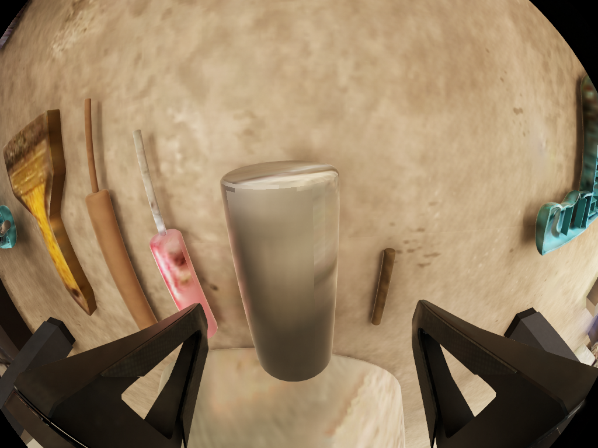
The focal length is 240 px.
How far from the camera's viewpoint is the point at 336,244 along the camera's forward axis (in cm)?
10.6

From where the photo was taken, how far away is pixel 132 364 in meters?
0.047

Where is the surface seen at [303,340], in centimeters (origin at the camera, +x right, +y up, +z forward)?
(0.2, -5.9, 11.2)

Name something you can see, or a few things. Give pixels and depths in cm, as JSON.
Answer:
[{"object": "grey cylinder", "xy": [292, 244], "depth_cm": 8.8}, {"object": "red screwdriver", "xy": [174, 278], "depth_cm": 13.1}, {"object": "yellow brush", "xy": [38, 168], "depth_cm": 10.4}, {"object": "brown screwdriver", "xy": [107, 217], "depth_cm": 12.3}]

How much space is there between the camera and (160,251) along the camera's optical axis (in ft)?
0.402

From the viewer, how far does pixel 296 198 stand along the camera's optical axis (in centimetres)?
8.2

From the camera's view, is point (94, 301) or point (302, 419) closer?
point (302, 419)

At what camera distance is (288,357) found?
117 millimetres

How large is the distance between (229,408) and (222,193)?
16.0 centimetres

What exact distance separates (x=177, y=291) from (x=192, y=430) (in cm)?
11.8

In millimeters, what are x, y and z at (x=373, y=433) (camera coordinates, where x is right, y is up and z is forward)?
(60, -170, 138)

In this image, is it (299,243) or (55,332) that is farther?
(55,332)

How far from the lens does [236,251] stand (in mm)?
99

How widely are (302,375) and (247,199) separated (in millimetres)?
111

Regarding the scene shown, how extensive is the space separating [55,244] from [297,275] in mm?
209

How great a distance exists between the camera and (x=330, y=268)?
0.105 metres

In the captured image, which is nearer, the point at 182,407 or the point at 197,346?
the point at 182,407

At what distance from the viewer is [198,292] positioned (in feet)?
0.474
